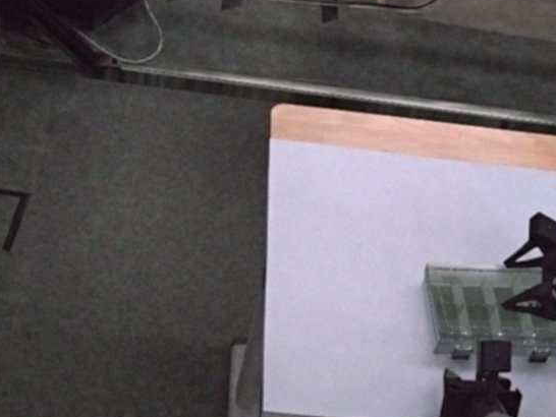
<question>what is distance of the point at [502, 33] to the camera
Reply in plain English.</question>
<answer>The point at [502, 33] sits about 3.25 m away.</answer>
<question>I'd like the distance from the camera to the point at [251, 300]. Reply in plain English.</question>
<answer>The depth is 2.56 m.</answer>
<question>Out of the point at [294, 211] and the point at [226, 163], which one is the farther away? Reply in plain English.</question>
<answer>I'd go with the point at [226, 163].</answer>
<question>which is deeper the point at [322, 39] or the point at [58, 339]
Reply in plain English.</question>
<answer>The point at [322, 39], by depth.</answer>
